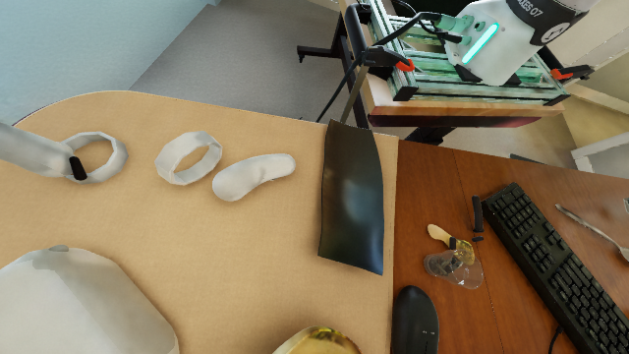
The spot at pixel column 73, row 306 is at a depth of 6.3 inches.
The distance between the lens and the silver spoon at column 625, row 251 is 15.7 inches.
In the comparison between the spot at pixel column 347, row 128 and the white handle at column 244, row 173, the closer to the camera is the white handle at column 244, row 173.
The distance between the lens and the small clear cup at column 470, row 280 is 10.6 inches.
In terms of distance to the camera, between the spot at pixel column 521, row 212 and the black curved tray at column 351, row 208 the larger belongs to the spot at pixel column 521, row 212.
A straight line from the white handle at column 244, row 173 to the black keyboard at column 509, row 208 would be 20.0 inches long.
